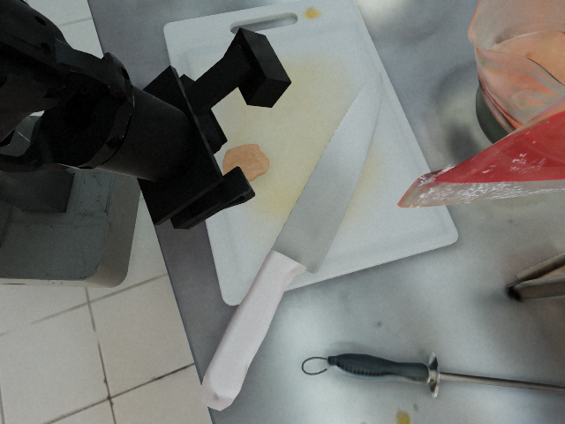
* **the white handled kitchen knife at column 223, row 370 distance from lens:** 29.0 cm
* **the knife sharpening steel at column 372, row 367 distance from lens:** 30.1 cm
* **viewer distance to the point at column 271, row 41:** 42.3 cm
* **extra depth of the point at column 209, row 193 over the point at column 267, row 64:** 4.5 cm
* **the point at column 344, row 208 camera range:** 35.4 cm
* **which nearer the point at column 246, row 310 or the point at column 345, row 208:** the point at column 246, row 310
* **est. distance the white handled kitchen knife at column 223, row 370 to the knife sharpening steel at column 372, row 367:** 12.9 cm
